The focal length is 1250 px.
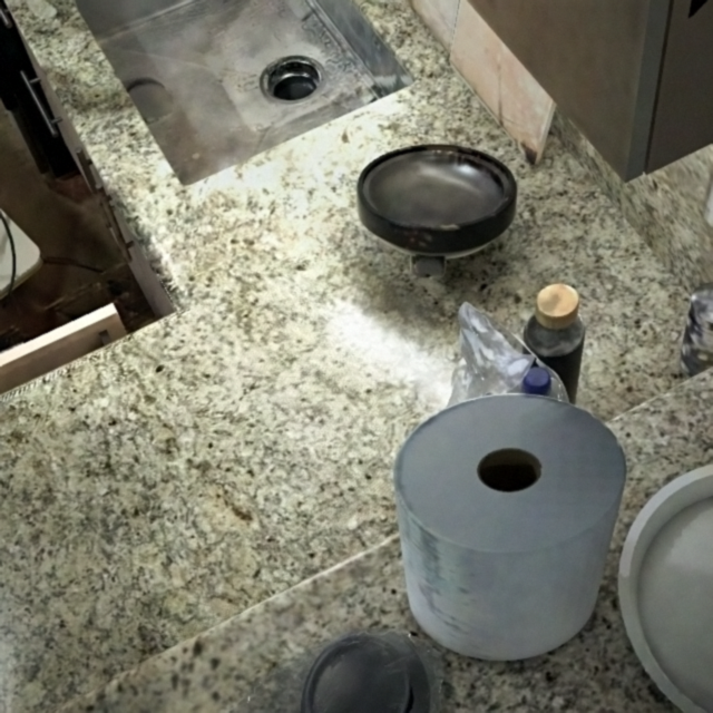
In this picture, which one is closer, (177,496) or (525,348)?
(525,348)

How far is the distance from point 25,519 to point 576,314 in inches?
27.72

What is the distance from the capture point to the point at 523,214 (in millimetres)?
1701

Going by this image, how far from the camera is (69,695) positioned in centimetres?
140.1

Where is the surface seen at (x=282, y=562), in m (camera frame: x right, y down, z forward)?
(-0.086, 0.240, 1.464)

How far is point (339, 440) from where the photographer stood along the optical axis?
154.2cm

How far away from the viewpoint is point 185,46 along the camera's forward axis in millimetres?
2140

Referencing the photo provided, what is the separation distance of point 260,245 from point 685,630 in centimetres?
77.4

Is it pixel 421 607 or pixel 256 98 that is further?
pixel 256 98

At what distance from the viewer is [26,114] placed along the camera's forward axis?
9.208ft

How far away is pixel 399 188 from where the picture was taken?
1.67 m

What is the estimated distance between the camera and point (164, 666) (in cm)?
129.0

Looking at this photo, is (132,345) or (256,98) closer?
(132,345)

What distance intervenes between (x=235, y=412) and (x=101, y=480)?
0.18m

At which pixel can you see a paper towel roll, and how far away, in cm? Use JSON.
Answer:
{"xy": [490, 478], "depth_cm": 110.7}

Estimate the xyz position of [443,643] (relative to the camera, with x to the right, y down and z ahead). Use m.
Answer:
(0.088, 0.289, 1.264)

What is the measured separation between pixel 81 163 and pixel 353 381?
0.74 m

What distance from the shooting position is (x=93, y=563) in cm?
148.4
